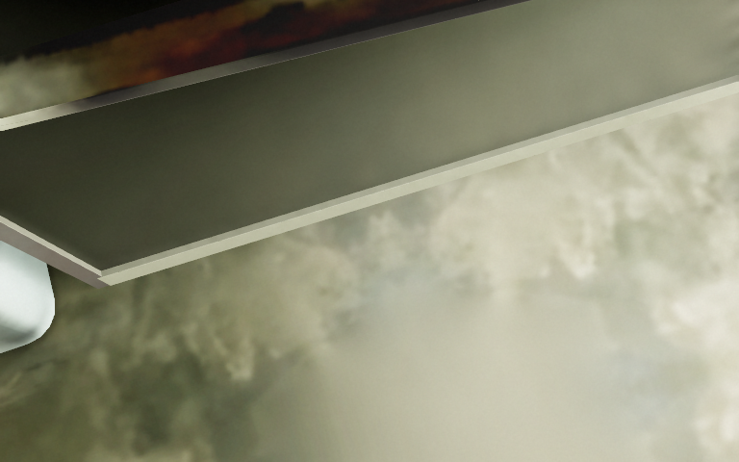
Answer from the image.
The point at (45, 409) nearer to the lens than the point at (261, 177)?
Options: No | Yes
No
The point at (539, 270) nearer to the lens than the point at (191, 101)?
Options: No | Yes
No
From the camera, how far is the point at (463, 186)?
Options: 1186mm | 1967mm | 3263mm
1186mm
